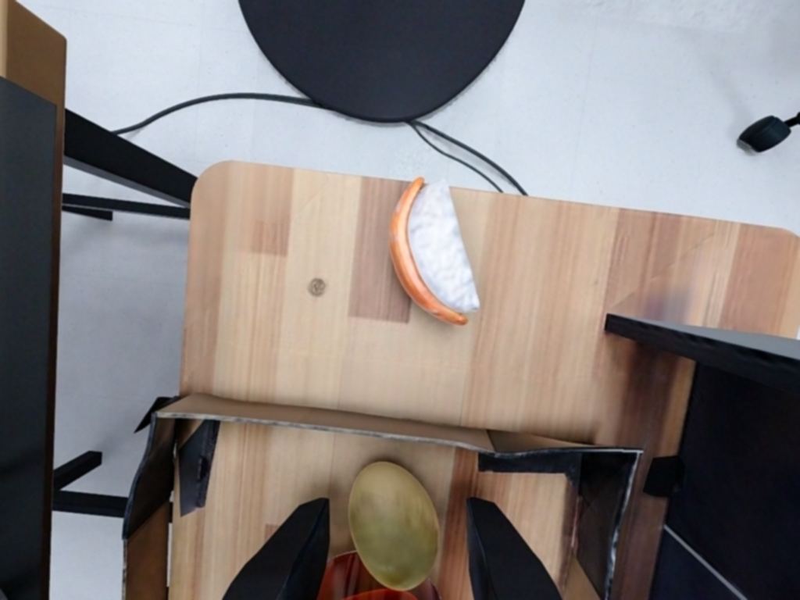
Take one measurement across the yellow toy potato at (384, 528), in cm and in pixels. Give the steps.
Actual size ~ 3.4 cm
Opposite edges: (353, 539), (435, 511)
Size in pixels = sqrt((435 - 353)**2 + (539 - 511)**2) = 87 px
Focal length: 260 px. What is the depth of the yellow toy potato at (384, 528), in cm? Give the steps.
Distance from the camera = focal length * actual size / size in pixels = 260 * 3.4 / 87 = 10.2 cm
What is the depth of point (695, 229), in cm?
12.0
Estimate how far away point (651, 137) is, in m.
0.630
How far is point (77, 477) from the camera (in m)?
0.625
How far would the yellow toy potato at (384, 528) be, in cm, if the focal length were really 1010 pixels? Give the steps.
Distance from the camera = focal length * actual size / size in pixels = 1010 * 3.4 / 87 = 39.5 cm
